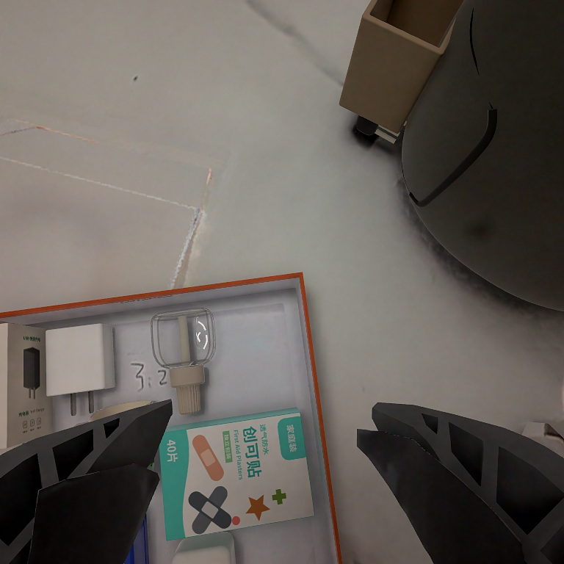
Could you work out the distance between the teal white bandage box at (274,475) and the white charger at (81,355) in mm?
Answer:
160 mm
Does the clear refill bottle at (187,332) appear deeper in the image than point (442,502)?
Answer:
Yes
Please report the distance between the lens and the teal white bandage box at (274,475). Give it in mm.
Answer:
263 mm
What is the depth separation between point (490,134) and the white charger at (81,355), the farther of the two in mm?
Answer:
82 mm
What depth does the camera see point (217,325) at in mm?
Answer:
313 mm
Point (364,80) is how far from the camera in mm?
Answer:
273 mm
